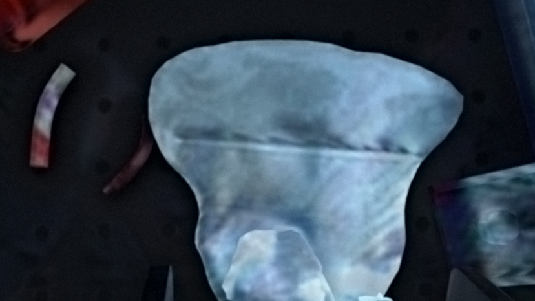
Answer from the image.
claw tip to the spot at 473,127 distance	98 mm.
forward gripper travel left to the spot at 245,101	30 mm.
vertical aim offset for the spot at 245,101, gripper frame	Up by 55 mm.
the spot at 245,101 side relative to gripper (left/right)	Left.
